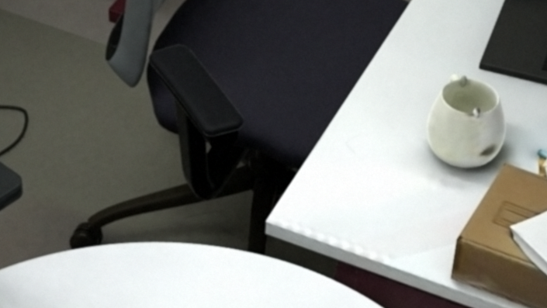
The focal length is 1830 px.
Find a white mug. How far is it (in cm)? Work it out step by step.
Position in the image: (473, 139)
Edges: (453, 165), (481, 81)
Span in pixels = sqrt((481 - 453)^2 + (165 - 81)^2) = 89 px
True span ≈ 13.4 cm
Depth = focal length * true span / span in pixels = 1830 * 13.4 / 89 = 275.5 cm
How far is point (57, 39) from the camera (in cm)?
408.5
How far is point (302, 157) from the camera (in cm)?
313.4
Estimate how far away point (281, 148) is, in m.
3.14
